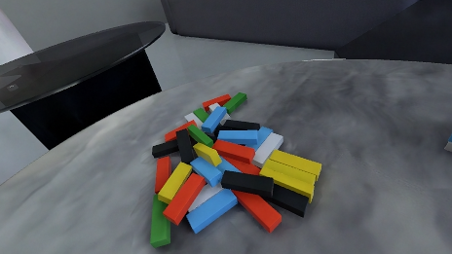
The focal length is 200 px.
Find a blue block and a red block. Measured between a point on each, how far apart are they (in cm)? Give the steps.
Blue block: pixel (227, 200), depth ~ 20.2 cm
Red block: pixel (221, 147), depth ~ 24.9 cm
Difference in the image plane ~ 4.5 cm
Depth difference = 24.9 - 20.2 = 4.7 cm
Straight-line distance = sqrt(difference in the image plane**2 + depth difference**2) = sqrt(4.5**2 + 4.7**2) = 6.5 cm
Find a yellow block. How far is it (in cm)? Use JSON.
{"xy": [298, 163], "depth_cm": 21.9}
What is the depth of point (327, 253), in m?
0.159
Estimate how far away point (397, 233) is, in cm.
16.0
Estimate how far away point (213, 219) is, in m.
0.198
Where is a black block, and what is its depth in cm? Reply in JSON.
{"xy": [282, 198], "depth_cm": 19.2}
